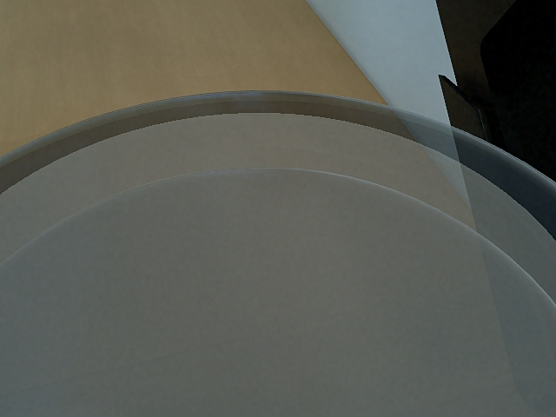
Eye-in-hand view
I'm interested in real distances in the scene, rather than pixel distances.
Estimate the distance that separates the point at (x=537, y=149) and the point at (x=448, y=102).
approx. 0.7 in
How far into the scene is the point at (x=483, y=34), counting from the camera?
approx. 3.3 in
From the camera, how far is the point at (x=526, y=162)?
approx. 3.1 in
